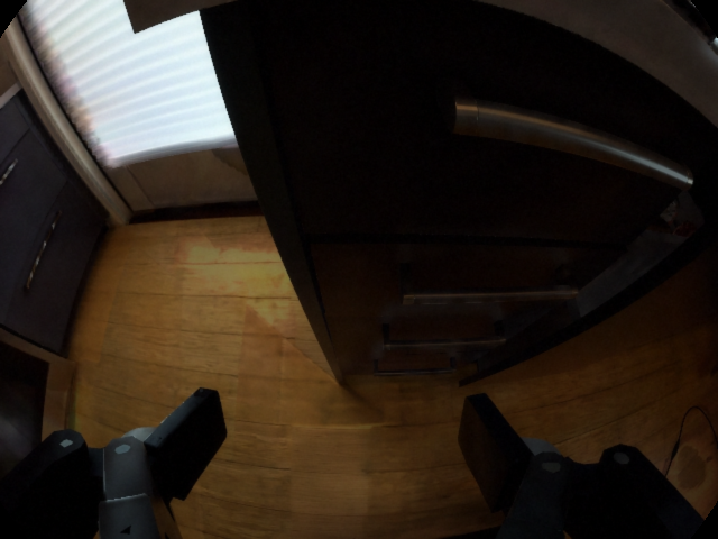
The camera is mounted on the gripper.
### Judging from the image, how far is the surface at [293, 245] from the lowest drawer seen at [458, 361]? Answer in inches. A rough figure will do.
21

### What's the distance from my viewpoint to the surface at [476, 416]? Answer in inches. A rough figure will do.
3

### Find the distance between the surface at [259, 419] and the camera. Answer in inches. A rough figure will do.
30

